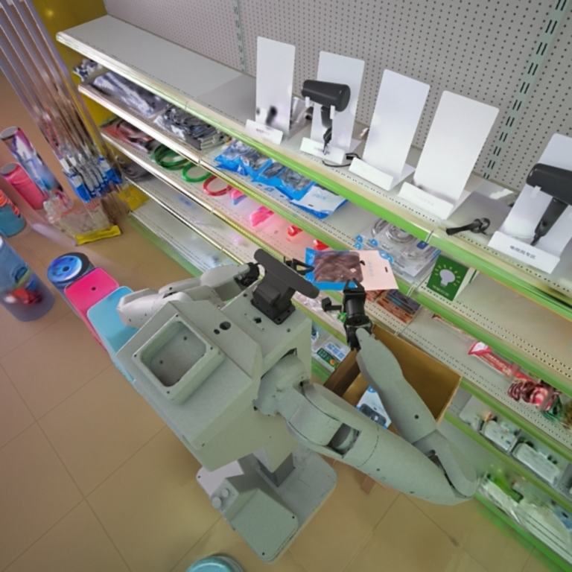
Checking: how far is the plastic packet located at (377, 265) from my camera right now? 1.36 metres
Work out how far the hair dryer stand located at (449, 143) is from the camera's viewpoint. 1.18 metres
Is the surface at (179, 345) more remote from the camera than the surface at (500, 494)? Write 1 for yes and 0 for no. 0
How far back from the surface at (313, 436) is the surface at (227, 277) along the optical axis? 0.46 metres
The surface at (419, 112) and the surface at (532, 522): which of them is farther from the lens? the surface at (532, 522)
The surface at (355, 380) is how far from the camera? 1.98 metres
